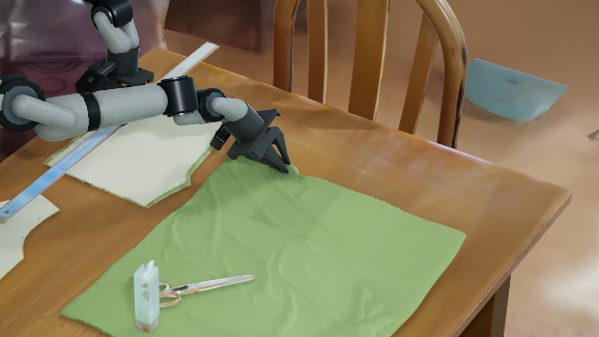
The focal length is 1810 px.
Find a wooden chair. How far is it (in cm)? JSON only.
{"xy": [456, 59], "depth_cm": 330.8}
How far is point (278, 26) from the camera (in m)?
3.512
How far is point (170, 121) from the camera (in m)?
3.326
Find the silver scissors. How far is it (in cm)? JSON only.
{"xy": [216, 284], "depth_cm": 292.6}
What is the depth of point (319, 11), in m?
3.457
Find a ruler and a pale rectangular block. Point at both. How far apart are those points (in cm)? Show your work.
Ruler: at (16, 201), depth ≈ 303.4 cm
Pale rectangular block: at (150, 289), depth ≈ 278.9 cm
Gap in the image plane ≈ 27.6 cm
Depth gap = 303.4 - 278.9 = 24.5 cm
Total distance = sqrt(gap in the image plane^2 + depth gap^2) = sqrt(27.6^2 + 24.5^2) = 36.9 cm
